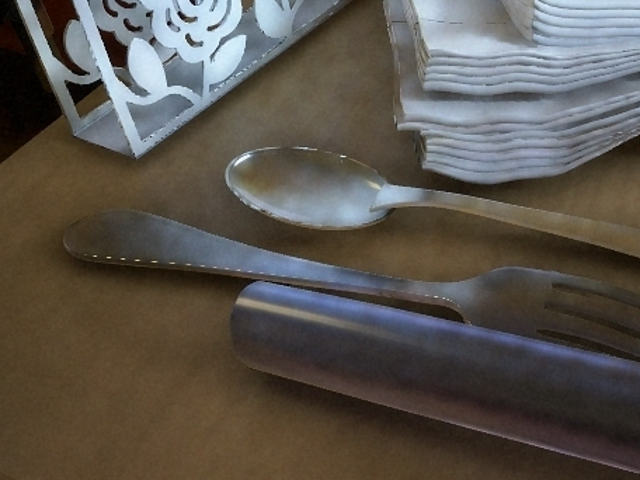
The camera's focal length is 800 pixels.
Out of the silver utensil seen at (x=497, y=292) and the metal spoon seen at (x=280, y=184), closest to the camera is the silver utensil.
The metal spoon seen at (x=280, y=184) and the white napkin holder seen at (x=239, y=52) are 85 mm apart.
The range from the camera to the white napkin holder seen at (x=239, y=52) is 333 mm.
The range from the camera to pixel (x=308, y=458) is 199 mm.
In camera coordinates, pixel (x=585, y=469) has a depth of 181 mm.
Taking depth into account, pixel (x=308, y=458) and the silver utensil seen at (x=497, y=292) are 63 mm apart.
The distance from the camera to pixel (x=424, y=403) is 182 mm.
